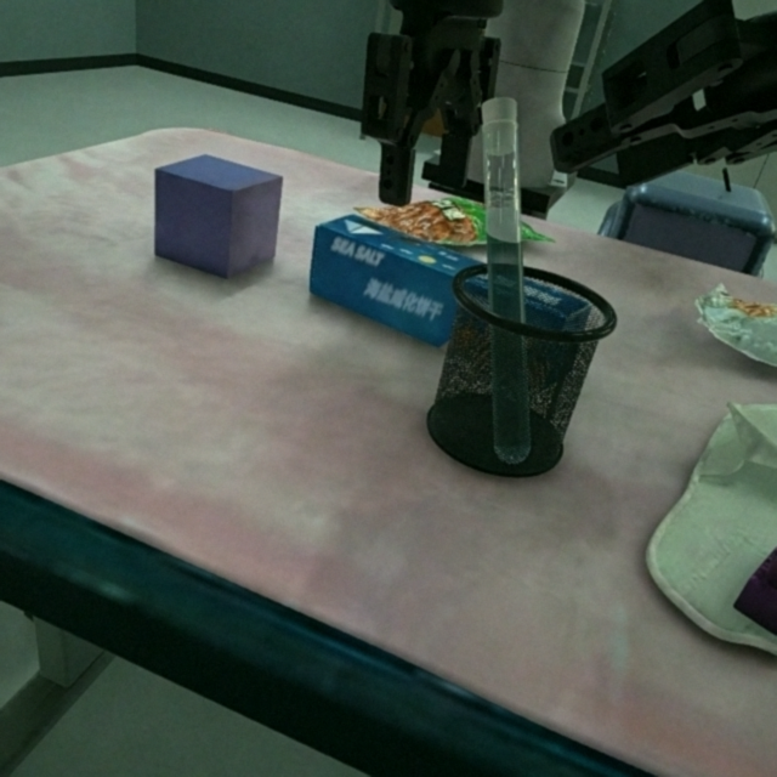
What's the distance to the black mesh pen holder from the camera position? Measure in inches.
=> 16.5 inches
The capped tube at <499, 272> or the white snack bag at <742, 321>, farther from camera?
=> the white snack bag
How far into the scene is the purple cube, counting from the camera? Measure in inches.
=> 21.6 inches
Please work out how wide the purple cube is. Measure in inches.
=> 3.9 inches
